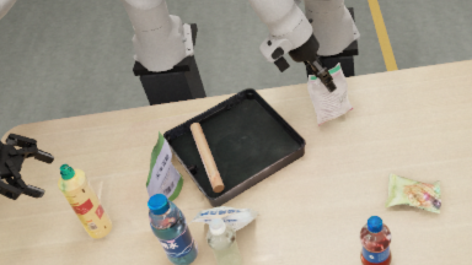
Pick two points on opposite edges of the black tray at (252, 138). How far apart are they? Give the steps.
Actual size ≈ 28.1 cm
Opposite edges: (186, 172), (281, 115)
Size in pixels = sqrt((281 - 186)^2 + (172 - 115)^2) = 111 px
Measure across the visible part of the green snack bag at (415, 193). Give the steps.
Actual size ≈ 11.6 cm
Opposite edges: (388, 190), (441, 196)
Size in pixels = sqrt((441 - 388)^2 + (196 - 190)^2) = 53 px
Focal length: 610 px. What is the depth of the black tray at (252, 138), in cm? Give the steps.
Distance = focal length * actual size / size in pixels = 610 * 28.1 / 111 = 154.4 cm
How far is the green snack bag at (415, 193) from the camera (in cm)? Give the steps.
Distance = focal length * actual size / size in pixels = 610 * 11.6 / 53 = 133.5 cm
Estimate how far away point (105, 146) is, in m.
1.639
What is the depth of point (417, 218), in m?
1.342
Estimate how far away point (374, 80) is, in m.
1.678
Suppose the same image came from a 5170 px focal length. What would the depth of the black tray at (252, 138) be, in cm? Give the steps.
Distance = focal length * actual size / size in pixels = 5170 * 28.1 / 111 = 1308.8 cm
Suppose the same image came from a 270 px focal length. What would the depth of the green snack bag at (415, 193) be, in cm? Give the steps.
Distance = focal length * actual size / size in pixels = 270 * 11.6 / 53 = 59.1 cm
